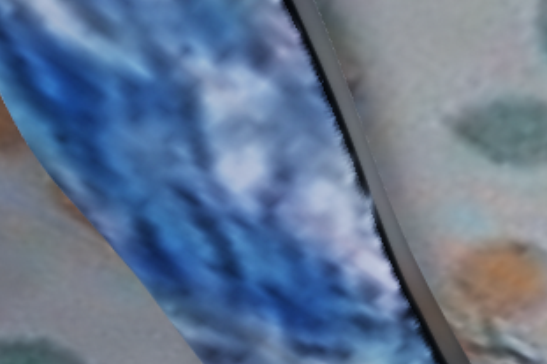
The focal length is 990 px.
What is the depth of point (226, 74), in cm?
16.4
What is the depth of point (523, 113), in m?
0.194
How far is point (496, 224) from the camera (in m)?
0.208
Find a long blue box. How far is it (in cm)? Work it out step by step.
Position in the image: (217, 123)
Opposite edges: (85, 217), (346, 80)
Apparent size = sqrt((346 - 85)^2 + (217 - 80)^2) = 295 px
True size: about 5.4 cm
Distance = focal length * true size / apparent size = 990 * 5.4 / 295 = 18.1 cm
